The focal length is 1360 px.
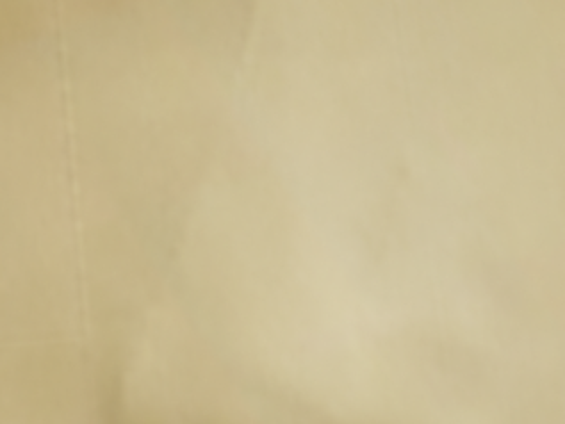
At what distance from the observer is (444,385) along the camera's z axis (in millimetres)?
160

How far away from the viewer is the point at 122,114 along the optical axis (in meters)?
0.166

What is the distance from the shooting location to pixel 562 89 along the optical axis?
17.4 cm

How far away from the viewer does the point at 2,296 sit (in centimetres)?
15.7

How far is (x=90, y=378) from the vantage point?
0.509 ft

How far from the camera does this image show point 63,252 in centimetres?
16.0

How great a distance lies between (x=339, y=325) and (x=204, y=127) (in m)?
0.029

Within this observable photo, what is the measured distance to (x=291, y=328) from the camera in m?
0.160

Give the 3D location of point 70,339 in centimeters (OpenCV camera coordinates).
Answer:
(-2.5, 1.5, 15.6)

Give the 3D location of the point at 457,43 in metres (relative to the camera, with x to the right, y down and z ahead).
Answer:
(0.021, -0.021, 0.175)

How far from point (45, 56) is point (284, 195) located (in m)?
0.034

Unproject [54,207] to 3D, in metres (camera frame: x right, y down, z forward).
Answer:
(-0.027, -0.001, 0.161)

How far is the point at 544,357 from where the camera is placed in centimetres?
16.3

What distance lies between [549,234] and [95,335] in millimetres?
56

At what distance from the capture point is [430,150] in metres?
0.170
